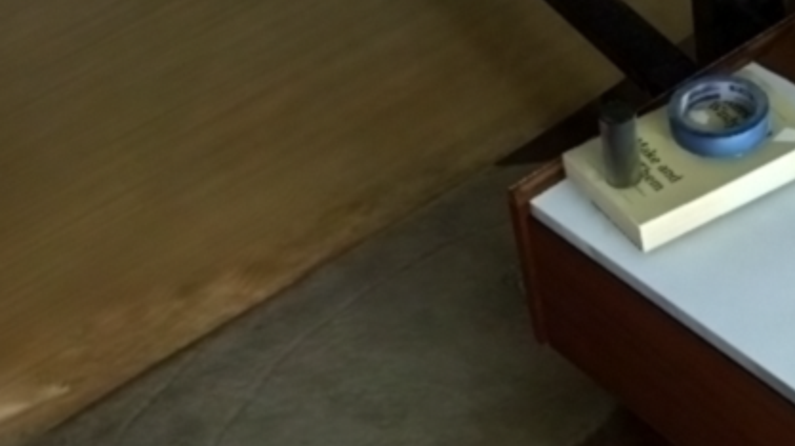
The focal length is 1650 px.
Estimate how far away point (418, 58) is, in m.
2.524
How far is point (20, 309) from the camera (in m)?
2.205
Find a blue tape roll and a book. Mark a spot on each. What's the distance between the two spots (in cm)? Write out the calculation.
Blue tape roll: pixel (736, 88), depth: about 156.1 cm
Book: pixel (683, 204), depth: about 147.6 cm
Difference in the image plane: about 12.4 cm
Depth difference = 156.1 - 147.6 = 8.5 cm
Straight-line distance = sqrt(difference in the image plane^2 + depth difference^2) = sqrt(12.4^2 + 8.5^2) = 15.0 cm
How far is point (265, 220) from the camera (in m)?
2.273
